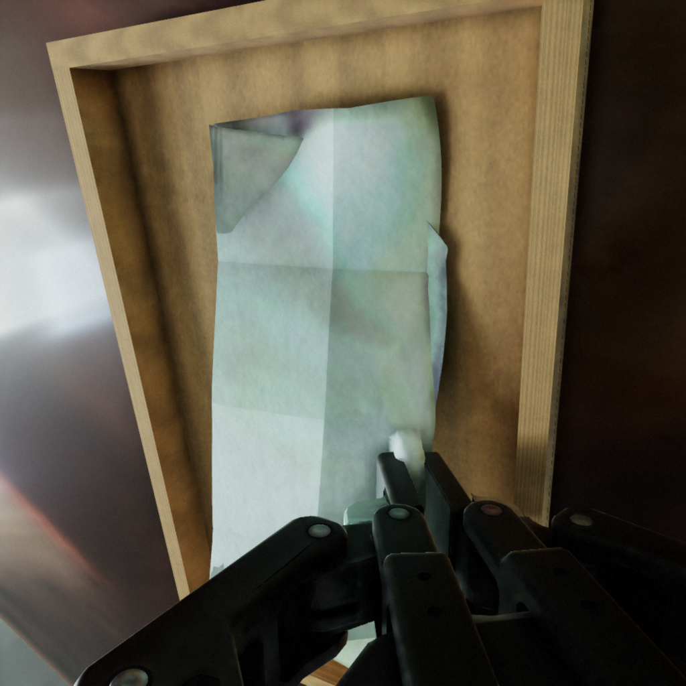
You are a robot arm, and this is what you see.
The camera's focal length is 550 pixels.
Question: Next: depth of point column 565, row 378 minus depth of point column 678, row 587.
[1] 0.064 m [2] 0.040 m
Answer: 1

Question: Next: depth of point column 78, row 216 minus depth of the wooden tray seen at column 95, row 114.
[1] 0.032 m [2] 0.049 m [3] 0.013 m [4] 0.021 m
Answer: 2

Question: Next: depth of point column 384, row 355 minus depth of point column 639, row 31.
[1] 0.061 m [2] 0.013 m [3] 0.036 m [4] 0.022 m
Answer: 3

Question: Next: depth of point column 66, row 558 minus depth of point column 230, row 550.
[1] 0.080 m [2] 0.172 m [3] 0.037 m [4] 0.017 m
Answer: 2

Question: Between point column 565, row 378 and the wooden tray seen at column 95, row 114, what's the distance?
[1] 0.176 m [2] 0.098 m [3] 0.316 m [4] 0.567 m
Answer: 1

